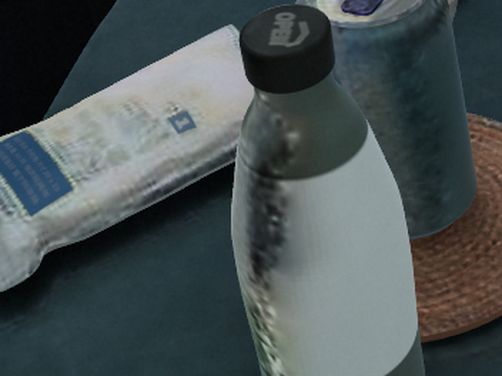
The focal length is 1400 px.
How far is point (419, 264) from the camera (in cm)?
64.0
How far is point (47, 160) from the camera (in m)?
0.694
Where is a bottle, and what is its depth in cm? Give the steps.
Position in the image: (362, 308)
Edges: (239, 285), (410, 254)
Size in the image = sqrt((410 - 239)**2 + (285 - 254)**2) = 174 px
True size ~ 6.4 cm
Distance = focal length * true size / size in the image = 1400 * 6.4 / 174 = 51.5 cm
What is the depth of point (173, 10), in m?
0.844
